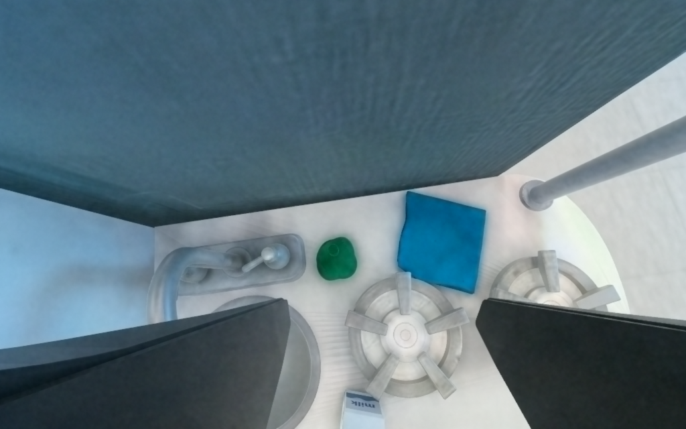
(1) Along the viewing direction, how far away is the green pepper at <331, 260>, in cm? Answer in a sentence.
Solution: The camera sees the green pepper at <331, 260> at a depth of 31.5 centimeters.
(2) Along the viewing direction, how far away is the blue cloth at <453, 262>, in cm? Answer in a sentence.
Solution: The camera sees the blue cloth at <453, 262> at a depth of 33.1 centimeters.
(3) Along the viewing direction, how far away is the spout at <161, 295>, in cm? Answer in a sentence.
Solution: The camera sees the spout at <161, 295> at a depth of 18.3 centimeters.
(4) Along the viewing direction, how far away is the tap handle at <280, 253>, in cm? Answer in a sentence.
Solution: The camera sees the tap handle at <280, 253> at a depth of 30.4 centimeters.
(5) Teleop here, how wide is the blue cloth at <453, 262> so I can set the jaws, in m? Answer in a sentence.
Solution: For the blue cloth at <453, 262>, the width is 0.099 meters.
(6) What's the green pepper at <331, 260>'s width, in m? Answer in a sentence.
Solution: To grasp the green pepper at <331, 260>, the gripper must open about 0.047 meters.
